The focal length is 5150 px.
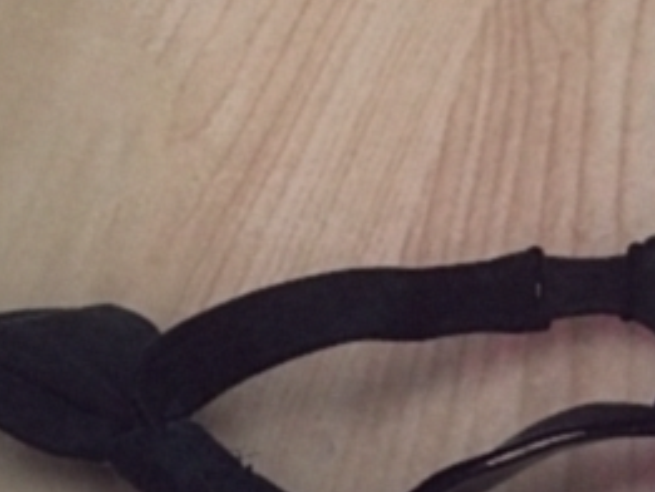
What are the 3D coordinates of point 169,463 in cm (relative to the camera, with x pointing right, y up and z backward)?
(-2.7, -3.7, -88.2)

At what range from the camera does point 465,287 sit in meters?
0.92

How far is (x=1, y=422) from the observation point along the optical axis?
2.926 ft

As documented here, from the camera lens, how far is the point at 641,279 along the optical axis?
3.052 feet

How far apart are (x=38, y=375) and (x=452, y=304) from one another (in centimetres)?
7.5

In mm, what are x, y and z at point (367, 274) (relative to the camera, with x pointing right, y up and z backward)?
(7, -5, -900)

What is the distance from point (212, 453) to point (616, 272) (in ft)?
0.29

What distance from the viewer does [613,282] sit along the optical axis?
930 mm

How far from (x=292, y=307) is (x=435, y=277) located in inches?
1.10

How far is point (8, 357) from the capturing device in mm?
898

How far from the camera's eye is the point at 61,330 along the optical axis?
2.982 feet

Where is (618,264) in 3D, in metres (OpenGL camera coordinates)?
(0.053, -0.003, -0.930)

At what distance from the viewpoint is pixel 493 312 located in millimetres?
919

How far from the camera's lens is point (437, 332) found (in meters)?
0.91

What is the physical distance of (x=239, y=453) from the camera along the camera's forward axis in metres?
0.90

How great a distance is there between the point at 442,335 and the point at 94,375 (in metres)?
0.06

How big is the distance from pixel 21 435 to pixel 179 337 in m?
0.03
